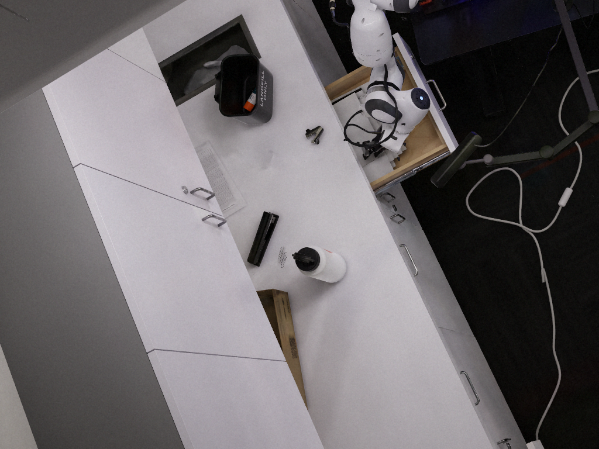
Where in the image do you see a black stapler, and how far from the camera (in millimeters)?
(261, 243), 3574 millimeters

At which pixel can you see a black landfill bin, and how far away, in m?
[235,69], 3.639 m

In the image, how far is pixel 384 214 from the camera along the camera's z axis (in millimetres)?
3529

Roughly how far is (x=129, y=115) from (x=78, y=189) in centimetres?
47.1

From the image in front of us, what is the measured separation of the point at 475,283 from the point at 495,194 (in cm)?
33.4

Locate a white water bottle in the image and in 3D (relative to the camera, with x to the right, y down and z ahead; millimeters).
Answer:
(308,263), at (25, 109, 3300)

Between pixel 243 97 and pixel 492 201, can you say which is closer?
pixel 243 97

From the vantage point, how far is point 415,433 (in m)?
3.37

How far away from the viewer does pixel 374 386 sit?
343.3 centimetres

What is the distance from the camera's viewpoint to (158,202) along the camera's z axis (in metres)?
2.76

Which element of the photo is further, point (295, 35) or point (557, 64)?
point (557, 64)

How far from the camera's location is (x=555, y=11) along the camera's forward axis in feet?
11.48

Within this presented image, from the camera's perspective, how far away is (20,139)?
8.254ft

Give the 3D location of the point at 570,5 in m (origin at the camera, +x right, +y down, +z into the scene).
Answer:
(0.803, -0.649, 3.480)

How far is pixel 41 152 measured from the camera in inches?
98.17

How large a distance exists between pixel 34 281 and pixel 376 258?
129.5cm

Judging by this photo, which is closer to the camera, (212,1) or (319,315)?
(319,315)

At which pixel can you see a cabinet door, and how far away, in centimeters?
(178, 249), 272.9 centimeters

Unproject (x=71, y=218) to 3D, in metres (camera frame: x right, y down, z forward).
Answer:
(-0.474, -0.012, 2.446)

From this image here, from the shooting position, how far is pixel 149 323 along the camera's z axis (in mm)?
2379

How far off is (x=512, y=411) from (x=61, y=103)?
224.8cm
